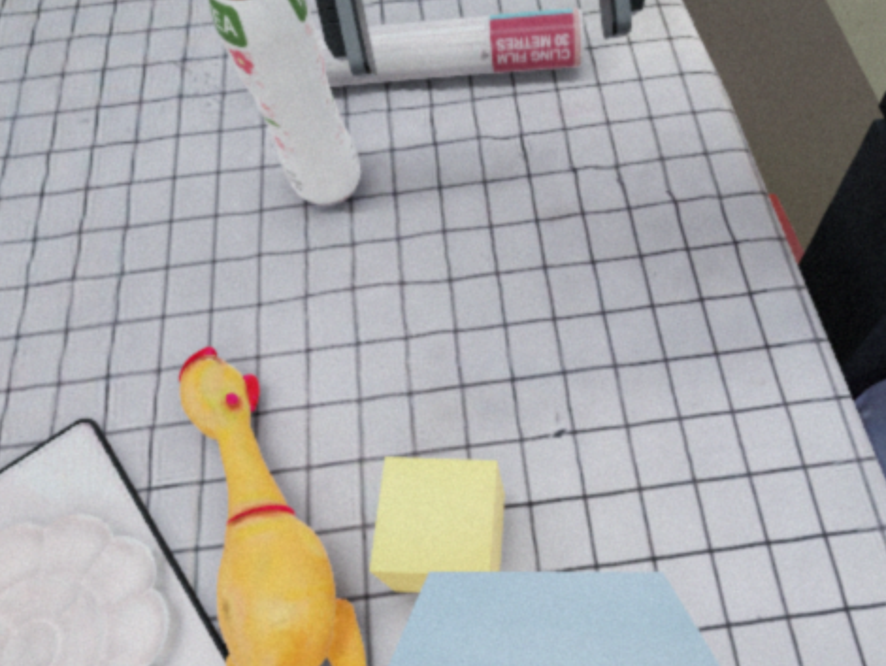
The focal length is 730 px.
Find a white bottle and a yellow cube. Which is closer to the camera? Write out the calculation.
White bottle: at (264, 51), depth ≈ 47.9 cm
Yellow cube: at (449, 536), depth ≈ 43.3 cm
Comparison: 43.3 < 47.9
Answer: yellow cube
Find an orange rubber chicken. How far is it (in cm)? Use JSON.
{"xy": [278, 563], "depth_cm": 44.1}
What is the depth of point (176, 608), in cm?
48.8
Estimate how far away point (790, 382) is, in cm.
54.2
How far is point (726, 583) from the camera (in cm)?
48.4
